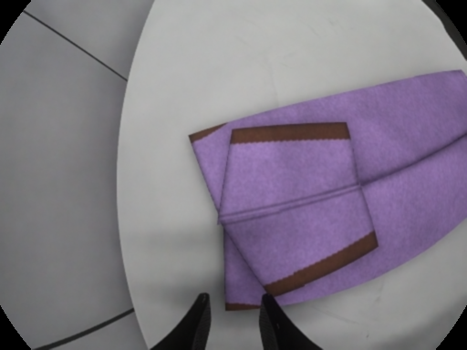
Measure how far pixel <412, 138> is from the gripper's fingertips. No need to be exact.
Answer:
Roughly 19 cm.
Estimate the sideways and vertical offset of pixel <401, 189> from the gripper's line of sight. No need to be exact.
Answer:
Right: 13 cm, up: 6 cm.
Give me the range from the camera to pixel <401, 189>. No need to be exact.
Answer:
Roughly 10 cm.
What two moves in the plane normal to the approach direction would put the TCP in line with pixel <223, 133>? No need to be exact.
Answer:
Left: 1 cm, up: 11 cm.
Along the approach direction, how far is pixel <223, 133> past the fingertips? No need to be exact.
Answer:
Roughly 8 cm.
